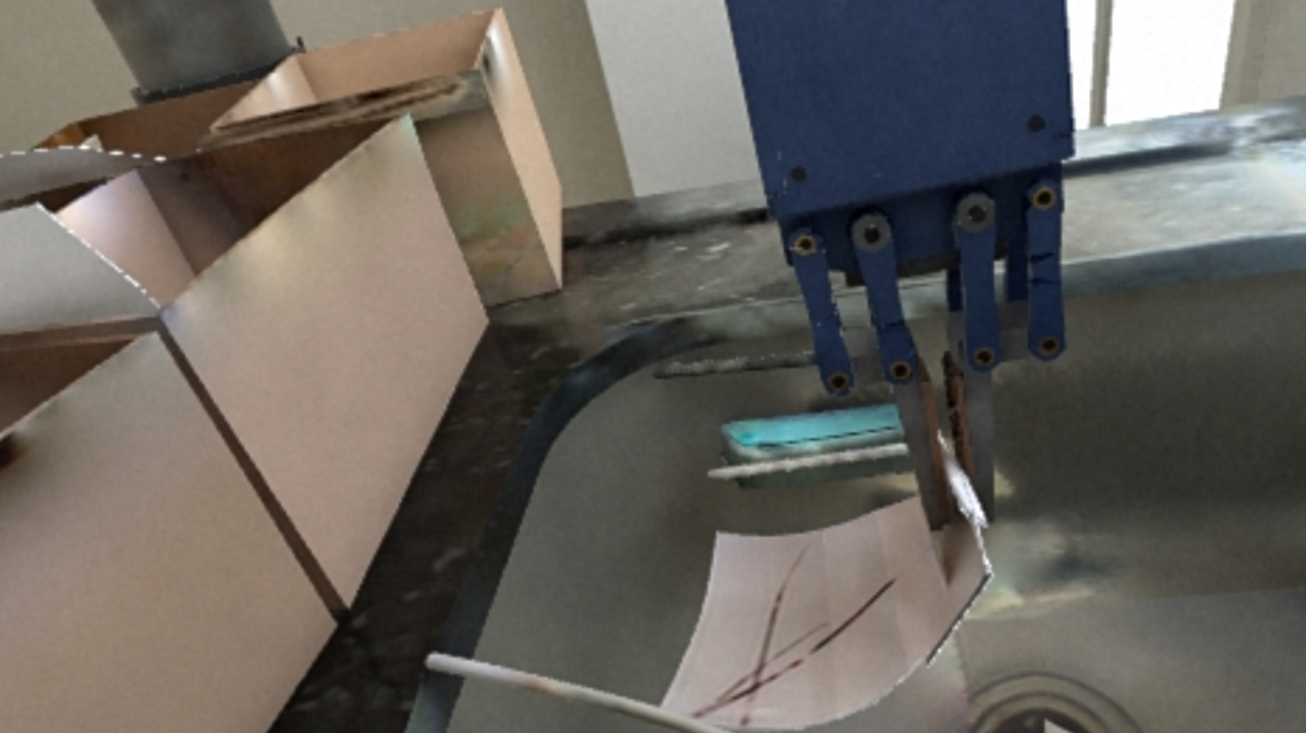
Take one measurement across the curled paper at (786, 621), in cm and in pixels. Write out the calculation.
True size ≈ 10.7 cm
Endpoints: (680, 669), (980, 536)
Apparent size = √((980 − 680)² + (669 − 536)²) = 328 px
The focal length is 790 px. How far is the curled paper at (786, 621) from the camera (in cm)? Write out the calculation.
Distance from the camera = focal length × true size / apparent size = 790 × 10.7 / 328 = 25.8 cm
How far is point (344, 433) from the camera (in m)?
0.28
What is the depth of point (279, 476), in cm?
24.5
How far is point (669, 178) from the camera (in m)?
2.06
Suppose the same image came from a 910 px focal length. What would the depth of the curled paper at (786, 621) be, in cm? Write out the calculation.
Distance from the camera = focal length × true size / apparent size = 910 × 10.7 / 328 = 29.7 cm
